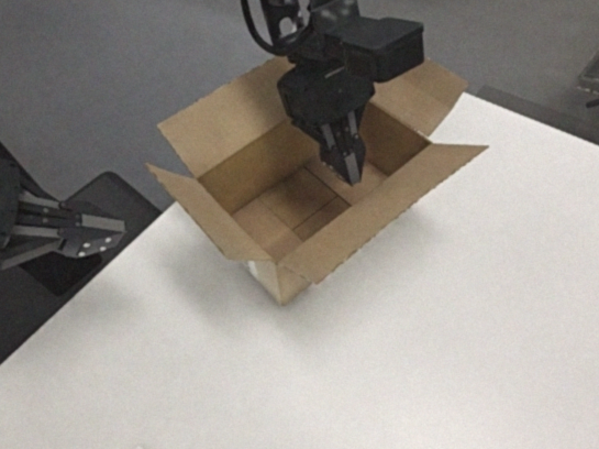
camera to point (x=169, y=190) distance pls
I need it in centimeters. Approximately 37.9cm
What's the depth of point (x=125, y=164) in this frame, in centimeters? Approximately 170.0cm
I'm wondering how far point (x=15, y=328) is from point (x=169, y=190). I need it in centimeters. Approximately 96.6cm
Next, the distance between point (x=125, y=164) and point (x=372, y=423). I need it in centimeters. Approximately 154.3cm
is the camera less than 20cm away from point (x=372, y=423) Nope
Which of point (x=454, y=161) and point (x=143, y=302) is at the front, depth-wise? Point (x=454, y=161)
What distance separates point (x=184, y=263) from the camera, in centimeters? Approximately 52.3cm
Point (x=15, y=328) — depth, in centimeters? Approximately 107.8cm
